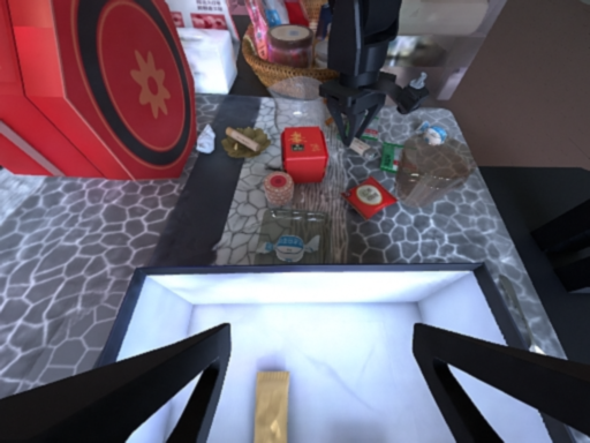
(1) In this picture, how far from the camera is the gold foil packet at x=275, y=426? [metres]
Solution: 0.201
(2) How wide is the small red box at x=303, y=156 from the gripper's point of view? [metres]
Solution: 0.072
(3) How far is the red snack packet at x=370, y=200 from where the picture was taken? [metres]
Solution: 0.349
